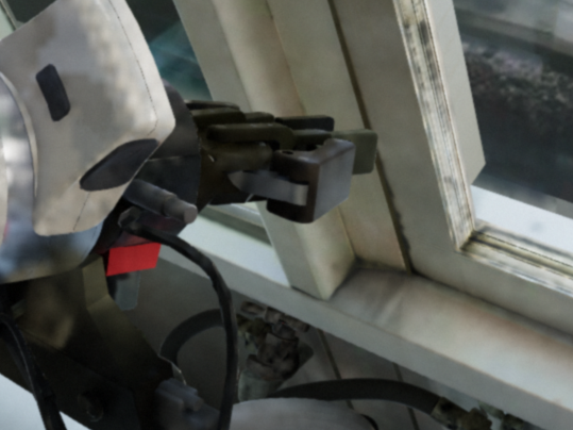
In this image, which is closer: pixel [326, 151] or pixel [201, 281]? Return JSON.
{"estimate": "pixel [326, 151]"}
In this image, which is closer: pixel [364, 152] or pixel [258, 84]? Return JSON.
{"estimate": "pixel [364, 152]"}
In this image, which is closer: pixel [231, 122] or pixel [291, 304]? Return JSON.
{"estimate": "pixel [231, 122]"}
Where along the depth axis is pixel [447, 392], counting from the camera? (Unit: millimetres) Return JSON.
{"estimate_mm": 1021}
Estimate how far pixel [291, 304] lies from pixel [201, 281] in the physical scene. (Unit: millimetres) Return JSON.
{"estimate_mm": 168}
